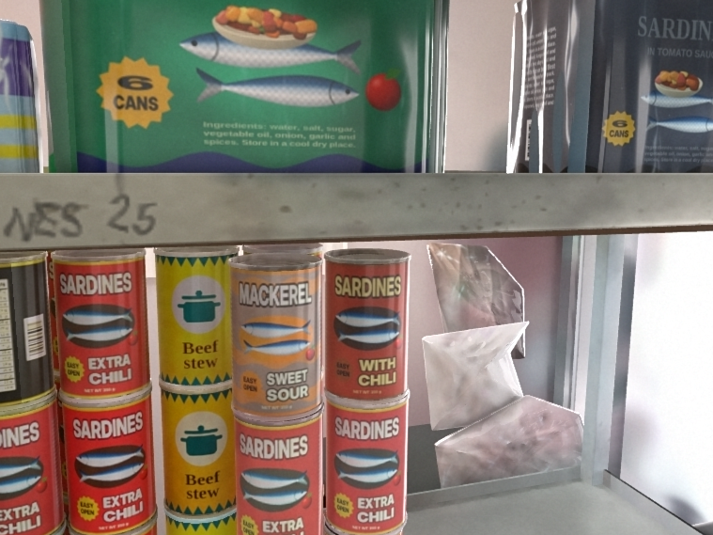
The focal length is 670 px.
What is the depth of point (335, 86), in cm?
25.6
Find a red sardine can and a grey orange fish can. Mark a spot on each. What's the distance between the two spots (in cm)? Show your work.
Red sardine can: at (2, 473), depth ≈ 38.6 cm
Grey orange fish can: at (291, 388), depth ≈ 37.2 cm
Gap in the image plane ≈ 17.7 cm
Depth gap = 38.6 − 37.2 = 1.4 cm
Total distance = √(gap in the image plane² + depth gap²) = √(17.7² + 1.4²) = 17.8 cm
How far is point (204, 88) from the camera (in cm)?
23.8
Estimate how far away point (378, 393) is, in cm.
39.9
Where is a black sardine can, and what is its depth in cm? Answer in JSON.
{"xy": [10, 317], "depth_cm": 37.7}
